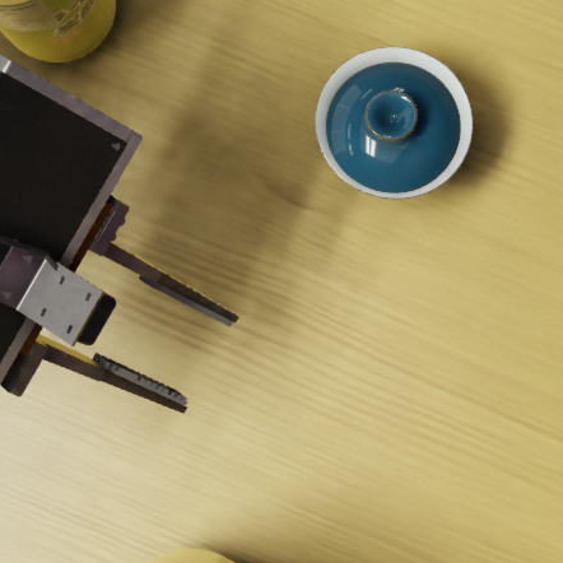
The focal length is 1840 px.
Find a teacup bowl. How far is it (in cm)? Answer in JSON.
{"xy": [349, 66], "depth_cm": 98.2}
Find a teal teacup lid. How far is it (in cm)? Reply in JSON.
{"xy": [386, 138], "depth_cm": 94.8}
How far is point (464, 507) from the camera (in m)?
0.99
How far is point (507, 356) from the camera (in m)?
1.00
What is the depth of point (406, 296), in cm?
100.8
